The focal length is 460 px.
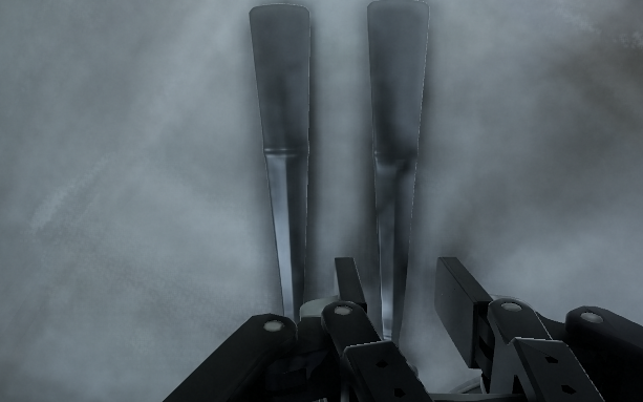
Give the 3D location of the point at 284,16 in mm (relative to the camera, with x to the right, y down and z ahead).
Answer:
(-12, -61, 150)

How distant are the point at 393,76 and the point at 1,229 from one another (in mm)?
143

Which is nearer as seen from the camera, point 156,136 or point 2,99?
point 2,99

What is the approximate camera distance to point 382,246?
0.542 ft

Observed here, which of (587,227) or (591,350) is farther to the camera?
(587,227)

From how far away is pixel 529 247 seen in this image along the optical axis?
17.5cm

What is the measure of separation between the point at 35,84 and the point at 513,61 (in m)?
0.155

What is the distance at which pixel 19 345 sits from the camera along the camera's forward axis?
0.175 meters

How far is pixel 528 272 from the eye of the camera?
17.7cm

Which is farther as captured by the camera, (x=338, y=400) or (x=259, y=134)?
(x=259, y=134)

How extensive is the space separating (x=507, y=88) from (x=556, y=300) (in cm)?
8.6

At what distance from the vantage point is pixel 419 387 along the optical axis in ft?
0.278

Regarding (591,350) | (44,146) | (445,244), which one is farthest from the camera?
(445,244)

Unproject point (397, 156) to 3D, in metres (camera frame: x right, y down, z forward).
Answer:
(0.026, -0.015, 0.158)

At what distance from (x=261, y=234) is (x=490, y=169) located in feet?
0.288

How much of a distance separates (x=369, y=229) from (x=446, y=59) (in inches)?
2.61

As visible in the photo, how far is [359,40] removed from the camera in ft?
0.512

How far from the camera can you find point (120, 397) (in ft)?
0.598

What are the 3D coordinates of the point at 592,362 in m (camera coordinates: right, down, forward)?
(0.068, 0.041, 0.114)

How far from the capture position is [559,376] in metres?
0.088

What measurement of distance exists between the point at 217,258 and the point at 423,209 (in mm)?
79

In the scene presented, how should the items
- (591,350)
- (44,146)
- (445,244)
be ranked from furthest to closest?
(445,244), (44,146), (591,350)

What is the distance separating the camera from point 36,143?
0.147 meters
